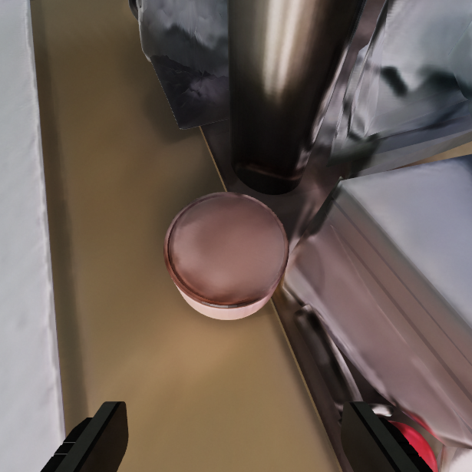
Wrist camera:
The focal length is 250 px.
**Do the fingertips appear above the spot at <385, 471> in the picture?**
Yes.

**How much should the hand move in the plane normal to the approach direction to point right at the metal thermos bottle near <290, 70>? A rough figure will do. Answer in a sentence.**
The alignment correction needed for the metal thermos bottle near <290, 70> in gripper coordinates is 3 cm to the right and 16 cm up.

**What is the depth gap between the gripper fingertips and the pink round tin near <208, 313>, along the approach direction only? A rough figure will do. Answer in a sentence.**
The along-axis distance from the fingertips to the pink round tin near <208, 313> works out to 8 cm.

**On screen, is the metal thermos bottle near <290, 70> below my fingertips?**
No.

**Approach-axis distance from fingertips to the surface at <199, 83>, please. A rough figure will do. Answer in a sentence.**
The approach-axis offset between the TCP and the surface at <199, 83> is 21 cm.

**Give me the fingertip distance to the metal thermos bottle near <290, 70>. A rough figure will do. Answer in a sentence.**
The metal thermos bottle near <290, 70> lies roughly 18 cm from the fingertips.

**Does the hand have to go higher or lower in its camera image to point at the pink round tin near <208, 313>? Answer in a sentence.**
In the wrist camera frame, the gripper points at the pink round tin near <208, 313> by going up.

